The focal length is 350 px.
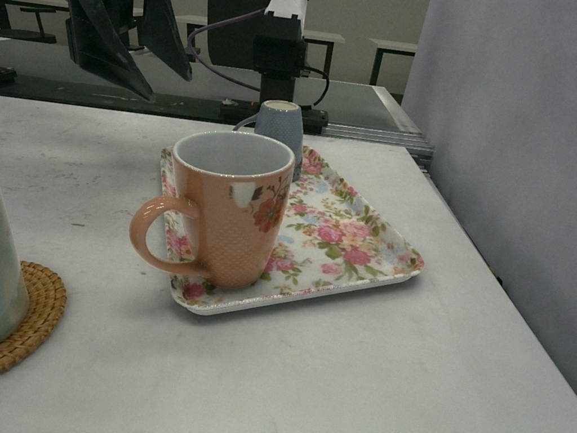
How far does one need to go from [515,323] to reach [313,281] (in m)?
0.163

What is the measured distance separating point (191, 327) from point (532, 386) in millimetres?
230

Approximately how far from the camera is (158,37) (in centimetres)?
39.8

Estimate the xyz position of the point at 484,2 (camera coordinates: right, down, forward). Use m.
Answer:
(0.293, -0.320, 0.518)

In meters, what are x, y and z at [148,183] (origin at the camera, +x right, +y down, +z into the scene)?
(-0.163, -0.038, 0.403)

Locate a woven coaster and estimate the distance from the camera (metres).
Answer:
(19,342), 0.207 metres

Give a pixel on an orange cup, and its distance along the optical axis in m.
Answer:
(248,218), 0.220 m

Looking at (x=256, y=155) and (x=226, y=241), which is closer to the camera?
(x=226, y=241)

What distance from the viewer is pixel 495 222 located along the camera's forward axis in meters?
0.418

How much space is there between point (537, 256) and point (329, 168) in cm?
24.5

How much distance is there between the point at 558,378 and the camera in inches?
9.27

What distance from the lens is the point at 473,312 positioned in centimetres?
28.1

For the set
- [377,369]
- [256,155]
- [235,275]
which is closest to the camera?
[377,369]

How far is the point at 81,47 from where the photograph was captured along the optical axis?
0.346m

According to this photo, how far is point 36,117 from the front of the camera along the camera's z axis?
54.3 centimetres

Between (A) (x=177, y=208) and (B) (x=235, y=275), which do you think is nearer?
(A) (x=177, y=208)

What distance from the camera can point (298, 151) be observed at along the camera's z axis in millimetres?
423

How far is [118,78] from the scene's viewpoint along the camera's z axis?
37.5 centimetres

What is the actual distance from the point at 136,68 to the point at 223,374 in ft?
1.012
